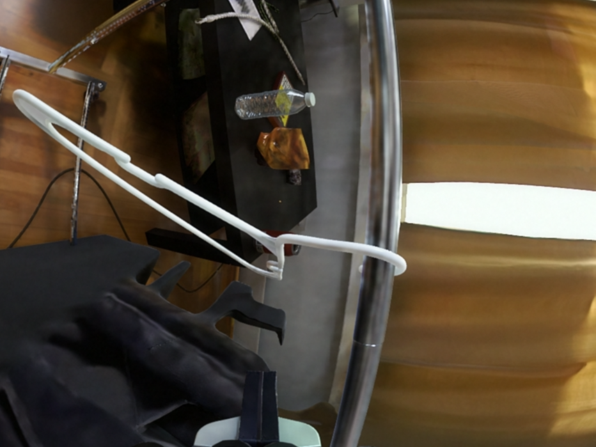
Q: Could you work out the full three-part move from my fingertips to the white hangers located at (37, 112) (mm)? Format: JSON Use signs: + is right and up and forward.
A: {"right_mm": -161, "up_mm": 130, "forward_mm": 69}
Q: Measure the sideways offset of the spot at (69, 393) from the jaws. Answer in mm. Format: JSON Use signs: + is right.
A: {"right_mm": -195}
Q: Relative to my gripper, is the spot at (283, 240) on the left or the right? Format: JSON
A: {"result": "right"}
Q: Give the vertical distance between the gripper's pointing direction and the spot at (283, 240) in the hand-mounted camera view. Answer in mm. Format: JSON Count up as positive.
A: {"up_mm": 38}
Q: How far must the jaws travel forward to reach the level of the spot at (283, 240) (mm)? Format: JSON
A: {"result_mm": 114}
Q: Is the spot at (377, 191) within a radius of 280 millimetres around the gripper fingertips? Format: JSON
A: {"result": true}
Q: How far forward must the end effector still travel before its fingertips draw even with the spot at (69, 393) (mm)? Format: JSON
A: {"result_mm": 100}
